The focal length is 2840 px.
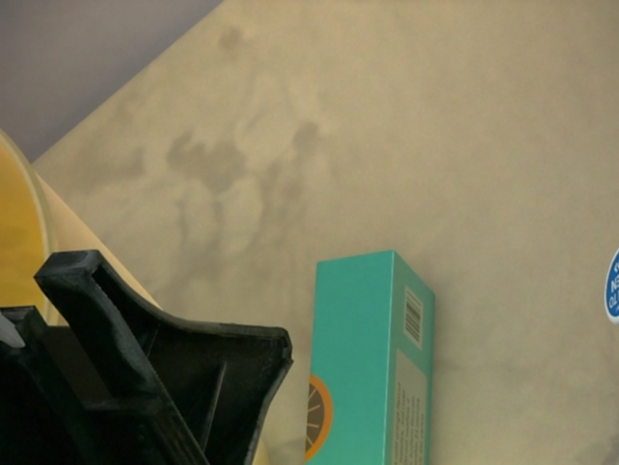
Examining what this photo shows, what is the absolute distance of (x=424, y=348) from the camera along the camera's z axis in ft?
4.270

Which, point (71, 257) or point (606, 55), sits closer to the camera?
point (71, 257)

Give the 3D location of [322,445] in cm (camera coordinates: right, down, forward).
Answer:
(0.6, 9.4, 125.6)

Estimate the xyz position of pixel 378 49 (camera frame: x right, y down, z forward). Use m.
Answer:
(0.034, -0.091, 1.405)

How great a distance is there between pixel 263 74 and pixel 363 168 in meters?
0.087

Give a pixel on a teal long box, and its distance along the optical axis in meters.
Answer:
(356, 327), 1.276 meters

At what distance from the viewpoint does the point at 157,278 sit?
55.14 inches

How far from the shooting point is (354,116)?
139.3 cm

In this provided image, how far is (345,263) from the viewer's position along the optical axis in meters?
1.295

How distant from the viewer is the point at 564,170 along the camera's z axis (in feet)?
4.349

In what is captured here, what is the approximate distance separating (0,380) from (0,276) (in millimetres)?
471

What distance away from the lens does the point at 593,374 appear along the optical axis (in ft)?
4.168

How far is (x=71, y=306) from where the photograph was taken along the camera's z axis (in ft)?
2.825

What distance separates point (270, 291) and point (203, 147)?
0.097 m

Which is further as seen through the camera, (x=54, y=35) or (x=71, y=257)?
(x=54, y=35)

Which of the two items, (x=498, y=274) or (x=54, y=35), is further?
(x=54, y=35)

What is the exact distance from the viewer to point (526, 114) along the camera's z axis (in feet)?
4.426

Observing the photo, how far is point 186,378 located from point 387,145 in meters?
0.482
